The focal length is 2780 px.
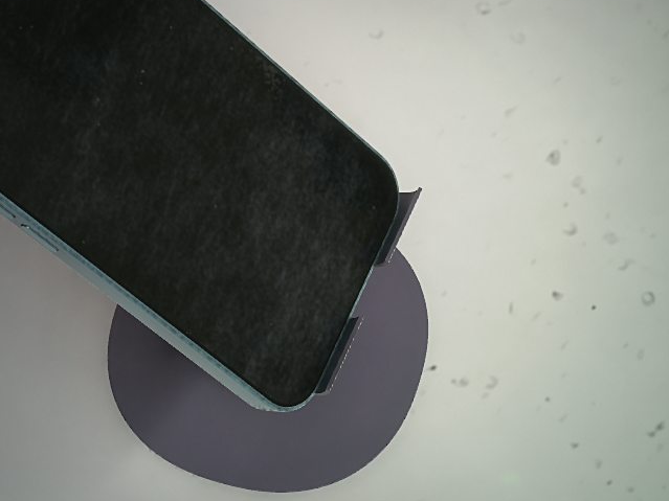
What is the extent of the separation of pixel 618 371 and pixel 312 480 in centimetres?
8.7

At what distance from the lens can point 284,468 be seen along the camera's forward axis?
730mm

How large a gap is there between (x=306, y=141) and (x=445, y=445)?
10.5 centimetres

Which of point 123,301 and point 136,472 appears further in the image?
point 136,472

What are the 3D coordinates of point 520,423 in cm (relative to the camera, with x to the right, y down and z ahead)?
(4.9, 4.6, 73.7)

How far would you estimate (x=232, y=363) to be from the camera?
658 mm

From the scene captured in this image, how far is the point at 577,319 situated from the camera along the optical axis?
0.749m

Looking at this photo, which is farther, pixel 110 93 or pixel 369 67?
pixel 369 67

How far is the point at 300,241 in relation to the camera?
67.3 centimetres

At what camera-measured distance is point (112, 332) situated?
2.446 ft

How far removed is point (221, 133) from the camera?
2.154 feet

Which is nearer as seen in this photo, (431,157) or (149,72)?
(149,72)

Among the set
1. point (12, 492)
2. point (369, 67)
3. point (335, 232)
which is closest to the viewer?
point (335, 232)

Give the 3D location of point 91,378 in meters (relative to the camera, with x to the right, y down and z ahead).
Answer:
(-0.065, 0.034, 0.742)

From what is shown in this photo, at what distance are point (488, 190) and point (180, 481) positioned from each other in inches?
4.64

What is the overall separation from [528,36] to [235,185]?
6.04 inches

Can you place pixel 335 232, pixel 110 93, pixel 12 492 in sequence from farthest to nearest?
pixel 12 492 > pixel 335 232 > pixel 110 93

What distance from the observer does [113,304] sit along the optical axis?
750mm

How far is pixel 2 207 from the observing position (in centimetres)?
61.8

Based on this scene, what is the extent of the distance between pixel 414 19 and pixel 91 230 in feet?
0.601

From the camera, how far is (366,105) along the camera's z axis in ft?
2.541

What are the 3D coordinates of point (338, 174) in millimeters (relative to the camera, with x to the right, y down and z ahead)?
(1, -19, 681)

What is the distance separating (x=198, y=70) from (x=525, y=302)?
0.141 meters
